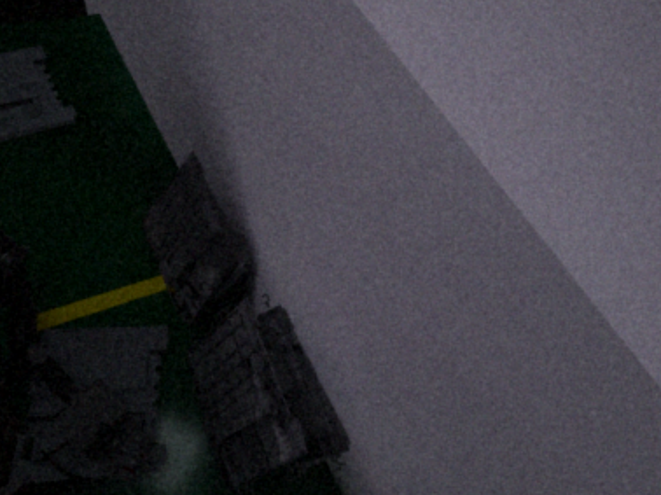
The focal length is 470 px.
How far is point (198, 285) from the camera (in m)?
1.469
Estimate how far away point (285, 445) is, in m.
1.176
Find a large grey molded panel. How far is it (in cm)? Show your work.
Position in the image: (231, 415)
Endpoints: (211, 327), (263, 475)
Size in the image = sqrt((263 - 211)^2 + (475 - 327)^2) = 157 px
True size ≈ 41.4 cm
Distance = focal length * true size / size in the image = 470 * 41.4 / 157 = 123.9 cm
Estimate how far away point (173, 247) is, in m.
1.511
